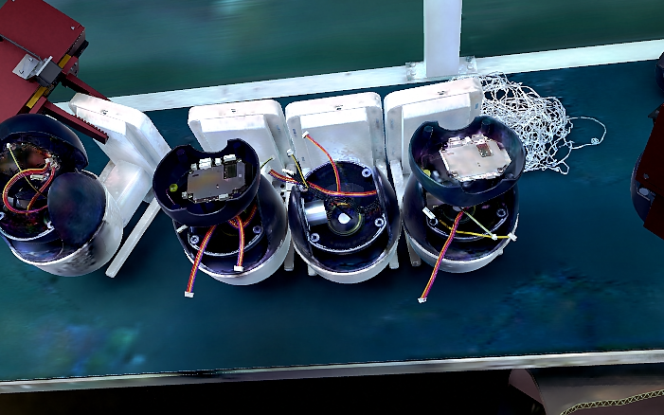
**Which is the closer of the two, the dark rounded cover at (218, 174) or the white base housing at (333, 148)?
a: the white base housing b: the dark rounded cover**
b: the dark rounded cover

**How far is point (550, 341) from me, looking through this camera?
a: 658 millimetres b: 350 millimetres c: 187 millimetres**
a: 658 millimetres

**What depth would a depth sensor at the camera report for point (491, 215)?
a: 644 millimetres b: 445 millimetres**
a: 644 millimetres

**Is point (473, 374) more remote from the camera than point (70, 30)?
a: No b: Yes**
b: Yes

